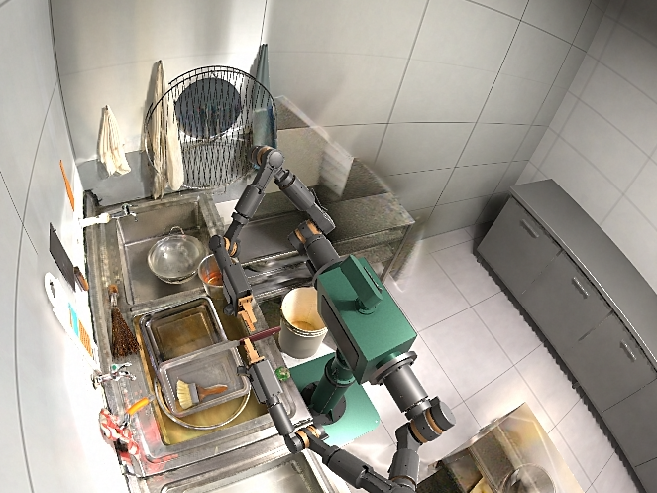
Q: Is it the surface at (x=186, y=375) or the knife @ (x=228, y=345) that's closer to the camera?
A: the knife @ (x=228, y=345)
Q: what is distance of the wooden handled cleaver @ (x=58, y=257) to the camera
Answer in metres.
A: 0.80 m
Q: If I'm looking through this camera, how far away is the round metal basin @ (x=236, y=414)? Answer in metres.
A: 1.14 m
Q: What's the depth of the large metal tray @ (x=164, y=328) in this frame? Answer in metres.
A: 1.26 m
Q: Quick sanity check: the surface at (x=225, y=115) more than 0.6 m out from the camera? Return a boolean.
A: true
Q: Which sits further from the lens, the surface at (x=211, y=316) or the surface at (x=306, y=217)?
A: the surface at (x=306, y=217)
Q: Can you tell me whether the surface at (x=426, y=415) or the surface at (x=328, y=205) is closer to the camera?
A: the surface at (x=426, y=415)
